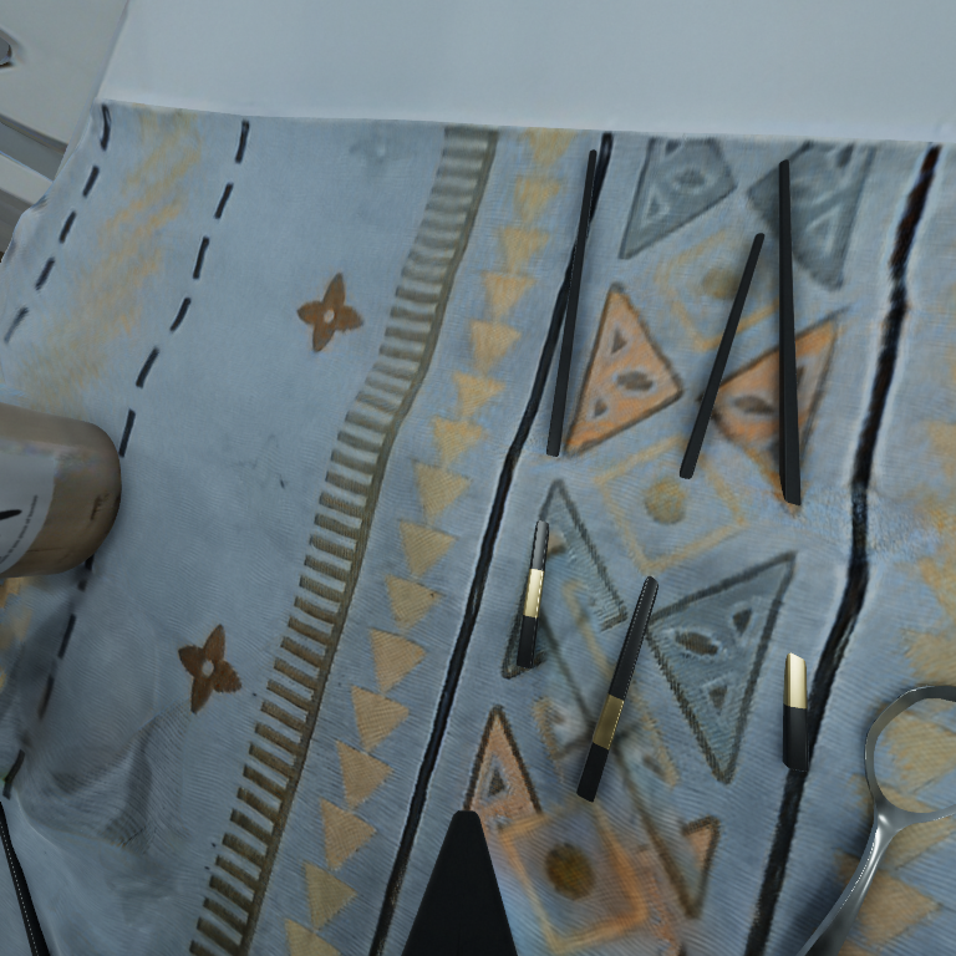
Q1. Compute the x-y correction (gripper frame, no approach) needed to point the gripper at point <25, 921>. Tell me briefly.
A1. Move 24 cm left and 18 cm down.

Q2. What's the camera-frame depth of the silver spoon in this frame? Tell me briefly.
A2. Approximately 14 cm.

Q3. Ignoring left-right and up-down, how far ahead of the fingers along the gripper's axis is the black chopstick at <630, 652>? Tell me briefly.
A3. 8 cm from the fingertips.

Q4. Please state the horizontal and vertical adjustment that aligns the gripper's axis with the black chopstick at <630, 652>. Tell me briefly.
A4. The gripper should go 6 cm right and 1 cm down.

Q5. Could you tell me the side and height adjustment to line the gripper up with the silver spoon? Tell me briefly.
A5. Approximately 13 cm right and 7 cm down.

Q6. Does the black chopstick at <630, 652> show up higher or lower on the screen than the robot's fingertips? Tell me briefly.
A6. The black chopstick at <630, 652> is higher in the picture.

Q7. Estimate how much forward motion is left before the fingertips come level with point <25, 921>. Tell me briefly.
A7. Roughly 10 cm.

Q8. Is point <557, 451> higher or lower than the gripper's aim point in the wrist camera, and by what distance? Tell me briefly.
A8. Roughly 6 cm up.

